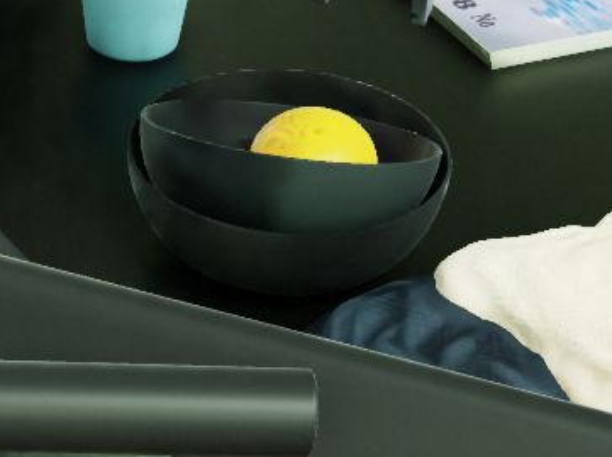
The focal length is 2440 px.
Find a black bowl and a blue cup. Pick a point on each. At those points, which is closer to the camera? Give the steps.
Black bowl: pixel (239, 258), depth ≈ 121.3 cm
Blue cup: pixel (131, 12), depth ≈ 144.3 cm
Compare the depths: 121.3 < 144.3
Closer: black bowl
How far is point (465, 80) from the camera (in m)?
1.486
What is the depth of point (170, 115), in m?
1.298
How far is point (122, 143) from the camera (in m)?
1.383
